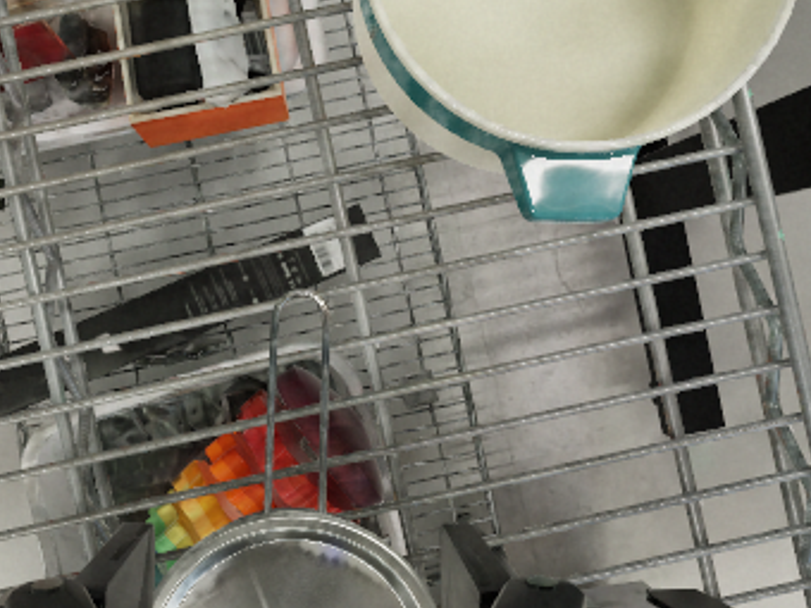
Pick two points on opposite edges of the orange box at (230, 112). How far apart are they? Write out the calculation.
Physical span ~ 13.3 cm
Edge pixels: (136, 132), (285, 101)
Apparent span = sqrt((285 - 136)**2 + (132 - 101)**2) = 152 px
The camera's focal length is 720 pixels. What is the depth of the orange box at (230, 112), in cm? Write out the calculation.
Depth = focal length * physical span / apparent span = 720 * 13.3 / 152 = 63.0 cm
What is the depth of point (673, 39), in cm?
25.4
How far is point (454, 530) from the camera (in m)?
0.146
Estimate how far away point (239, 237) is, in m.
0.985
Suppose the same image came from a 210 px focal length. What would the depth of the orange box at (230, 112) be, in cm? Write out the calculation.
Depth = focal length * physical span / apparent span = 210 * 13.3 / 152 = 18.4 cm
